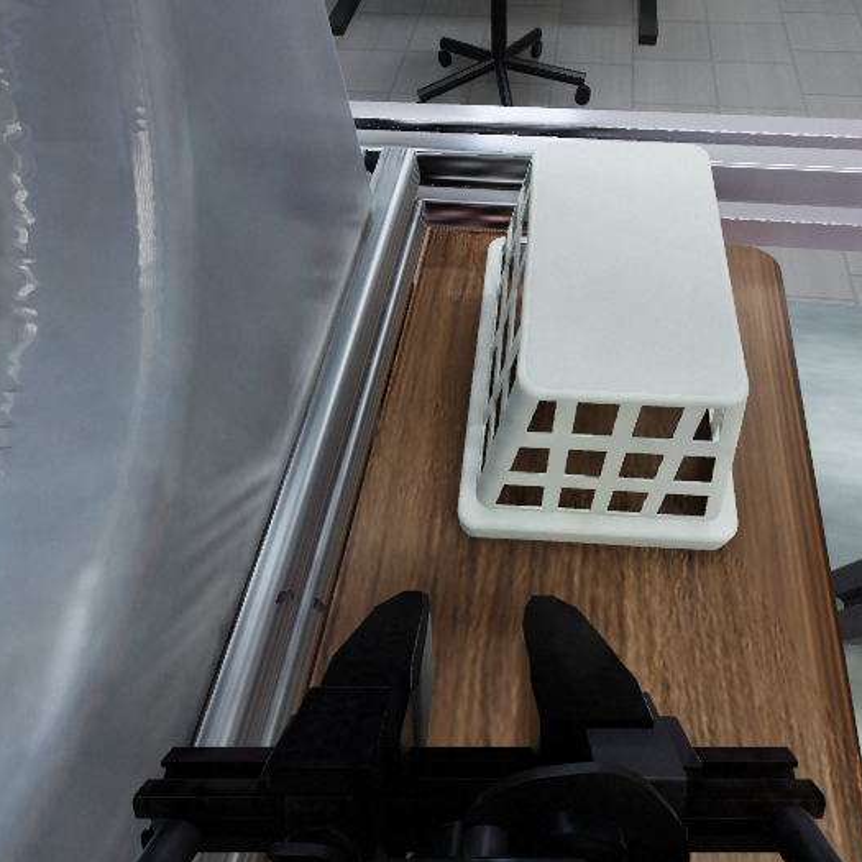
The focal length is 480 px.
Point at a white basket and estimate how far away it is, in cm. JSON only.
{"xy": [634, 302], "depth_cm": 13.8}
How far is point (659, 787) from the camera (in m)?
0.063
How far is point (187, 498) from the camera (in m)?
0.105
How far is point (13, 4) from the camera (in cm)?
8.1
